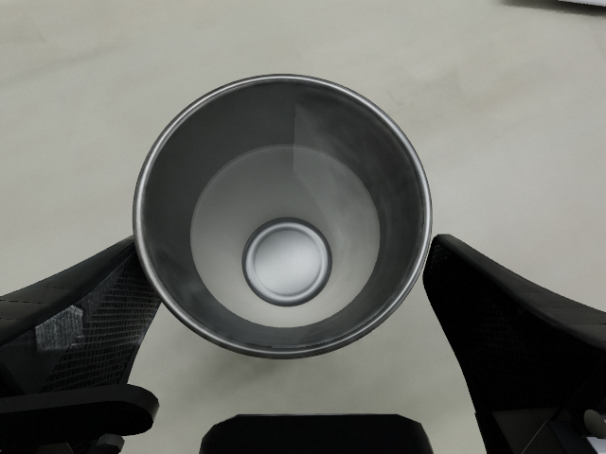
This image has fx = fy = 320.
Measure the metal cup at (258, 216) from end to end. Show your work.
True size ≈ 8.7 cm
Edges: (132, 216), (432, 216)
Size in pixels = 432 − 132 = 300 px
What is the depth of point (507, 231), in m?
0.23
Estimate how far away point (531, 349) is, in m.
0.07
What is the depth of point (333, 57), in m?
0.26
